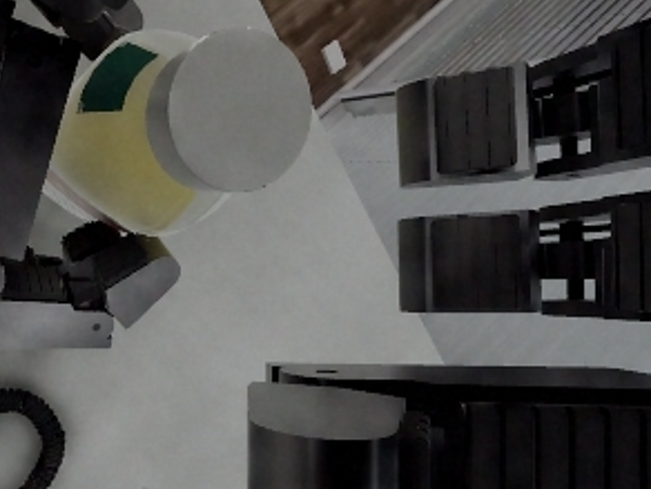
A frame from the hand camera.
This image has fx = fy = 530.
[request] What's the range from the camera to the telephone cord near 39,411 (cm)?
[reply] 27.5 centimetres
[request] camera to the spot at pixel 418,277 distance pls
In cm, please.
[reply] 14.3 centimetres
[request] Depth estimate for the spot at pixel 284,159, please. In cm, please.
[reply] 12.8 centimetres
